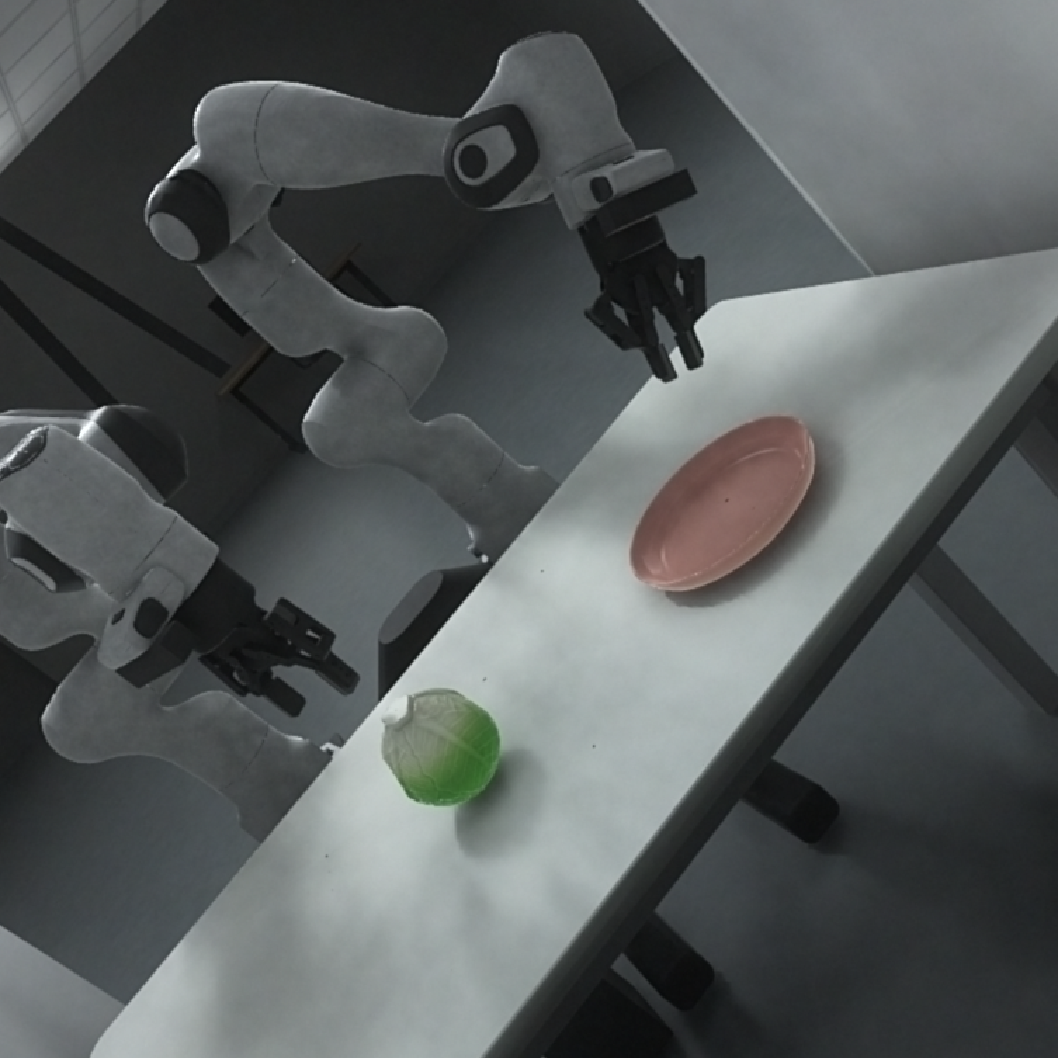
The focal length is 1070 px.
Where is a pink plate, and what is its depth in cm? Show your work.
Pixel: (729, 507)
Endpoints: (647, 582), (804, 425)
Size in the image = √((804 − 647)² + (582 − 425)²) = 222 px
Physical size ≈ 19.7 cm
Depth = focal length × physical size / size in the image = 1070 × 19.7 / 222 = 95.0 cm
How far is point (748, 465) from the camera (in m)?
1.02
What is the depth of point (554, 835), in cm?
85.1
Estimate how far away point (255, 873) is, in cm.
124.8
